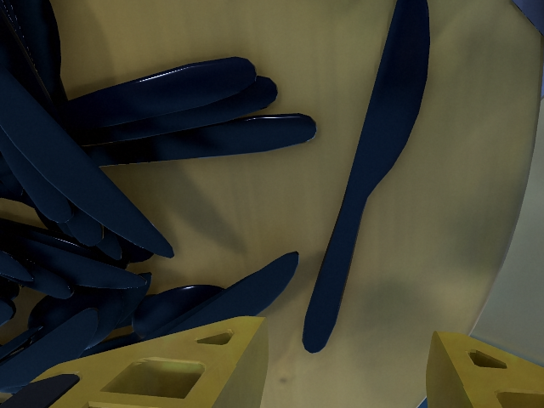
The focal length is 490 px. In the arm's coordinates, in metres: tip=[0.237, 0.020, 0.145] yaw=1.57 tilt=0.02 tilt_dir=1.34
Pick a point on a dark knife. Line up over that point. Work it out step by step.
Dark knife: pixel (405, 28)
Going straight down, the gripper lands at: (350, 146)
Gap right in the picture: about 0.015 m
Gap up in the picture: about 0.042 m
Picture right, in the arm's axes = (cos(yaw), sin(yaw)) = (cos(1.57), sin(1.57)) = (0.001, 1.000)
Picture up, in the arm's axes = (-sin(yaw), cos(yaw)) = (-1.000, 0.001)
Move = gap right * picture right + gap up * picture up = 0.015 * (0.001, 1.000) + 0.042 * (-1.000, 0.001) = (-0.042, 0.015) m
Target = tip + move = (0.237, 0.020) + (-0.042, 0.015) = (0.195, 0.035) m
Length of the move = sqrt((-0.042)^2 + 0.015^2) = 0.045 m
Lined up before moving (within 0.02 m)? 0.045 >= 0.02, so no
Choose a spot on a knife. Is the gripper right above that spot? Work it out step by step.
Knife: pixel (111, 275)
Going straight down, the gripper lands at: (350, 146)
Gap right in the picture: about -0.088 m
Gap up in the picture: about -0.050 m
Picture right, in the arm's axes = (cos(yaw), sin(yaw)) = (cos(1.57), sin(1.57)) = (0.001, 1.000)
Picture up, in the arm's axes = (-sin(yaw), cos(yaw)) = (-1.000, 0.001)
Move = gap right * picture right + gap up * picture up = -0.088 * (0.001, 1.000) + (-0.050) * (-1.000, 0.001) = (0.050, -0.088) m
Target = tip + move = (0.237, 0.020) + (0.050, -0.088) = (0.287, -0.068) m
Length of the move = sqrt(0.050^2 + (-0.088)^2) = 0.101 m
Lined up (within 0.02 m)? 0.101 >= 0.02, so no
